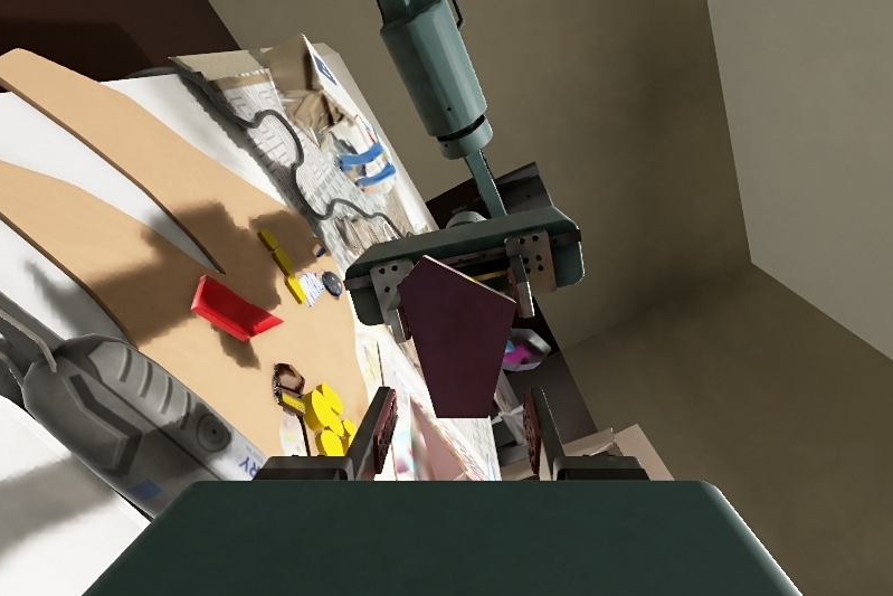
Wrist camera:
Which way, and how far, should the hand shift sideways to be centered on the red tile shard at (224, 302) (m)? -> About 0.157 metres left, I think.
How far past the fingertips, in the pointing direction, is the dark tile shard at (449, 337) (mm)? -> Estimated 26 millimetres.
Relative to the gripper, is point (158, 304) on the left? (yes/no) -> yes
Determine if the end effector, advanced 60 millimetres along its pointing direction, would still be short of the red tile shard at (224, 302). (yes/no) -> yes
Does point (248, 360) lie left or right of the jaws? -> I'd say left.
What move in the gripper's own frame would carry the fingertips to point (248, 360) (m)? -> It's 0.144 metres left, 0.021 metres down and 0.099 metres forward.
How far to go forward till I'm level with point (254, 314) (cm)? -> 12.8 centimetres or so.
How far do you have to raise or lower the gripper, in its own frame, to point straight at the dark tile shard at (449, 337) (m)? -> You'd move 0.023 metres up.
